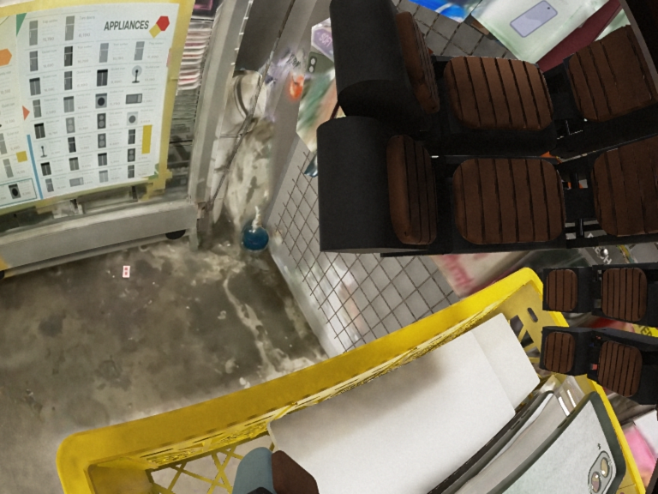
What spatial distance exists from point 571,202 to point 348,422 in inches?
5.68

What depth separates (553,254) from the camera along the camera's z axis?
289 mm

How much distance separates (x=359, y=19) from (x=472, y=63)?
0.108ft

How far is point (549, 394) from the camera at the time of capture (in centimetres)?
20.0

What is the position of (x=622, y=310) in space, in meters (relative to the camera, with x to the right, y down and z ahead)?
(0.101, 0.022, 0.081)

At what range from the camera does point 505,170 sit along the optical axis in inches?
2.39

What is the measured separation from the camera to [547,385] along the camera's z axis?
0.722ft

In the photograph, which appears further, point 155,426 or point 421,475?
point 421,475

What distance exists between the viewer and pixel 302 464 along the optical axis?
5.26 inches

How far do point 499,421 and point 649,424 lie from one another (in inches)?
8.63

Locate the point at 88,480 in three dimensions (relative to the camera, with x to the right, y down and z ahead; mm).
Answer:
(-81, 79, 72)

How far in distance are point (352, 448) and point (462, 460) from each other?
0.074 meters

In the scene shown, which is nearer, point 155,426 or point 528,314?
point 155,426

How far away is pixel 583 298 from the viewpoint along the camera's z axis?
0.110 meters

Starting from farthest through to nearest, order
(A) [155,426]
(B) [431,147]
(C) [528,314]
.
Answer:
(C) [528,314] > (A) [155,426] > (B) [431,147]

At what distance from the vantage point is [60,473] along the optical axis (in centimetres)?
6.7

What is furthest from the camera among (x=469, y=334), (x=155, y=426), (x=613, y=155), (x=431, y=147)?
(x=469, y=334)

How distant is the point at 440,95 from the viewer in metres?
0.064

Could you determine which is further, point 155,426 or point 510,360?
point 510,360

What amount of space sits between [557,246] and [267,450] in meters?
0.093

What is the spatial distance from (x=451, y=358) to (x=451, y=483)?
0.084 m

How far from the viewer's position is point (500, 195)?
61 mm

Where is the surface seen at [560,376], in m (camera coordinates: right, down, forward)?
(0.202, 0.113, 0.226)
